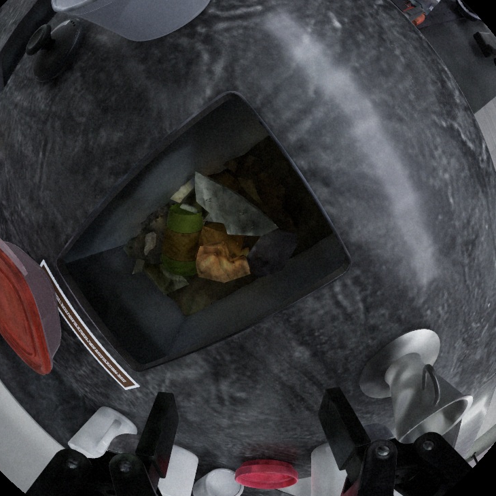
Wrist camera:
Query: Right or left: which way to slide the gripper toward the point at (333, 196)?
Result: right
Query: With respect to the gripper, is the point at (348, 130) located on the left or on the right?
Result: right
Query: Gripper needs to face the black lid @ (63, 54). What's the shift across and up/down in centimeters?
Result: left by 17.0, up by 24.8
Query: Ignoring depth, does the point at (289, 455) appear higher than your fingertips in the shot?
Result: no
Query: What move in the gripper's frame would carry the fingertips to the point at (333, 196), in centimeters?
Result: right by 5.6, up by 10.0, forward by 5.4
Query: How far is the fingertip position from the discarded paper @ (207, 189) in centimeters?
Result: 26.9
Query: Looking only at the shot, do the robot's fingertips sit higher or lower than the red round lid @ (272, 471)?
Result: higher
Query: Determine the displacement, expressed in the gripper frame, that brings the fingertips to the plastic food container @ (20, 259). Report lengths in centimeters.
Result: left by 23.9, up by 4.8, forward by 8.1
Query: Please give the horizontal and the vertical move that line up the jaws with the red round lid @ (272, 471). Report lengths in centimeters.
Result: right by 4.4, down by 24.6
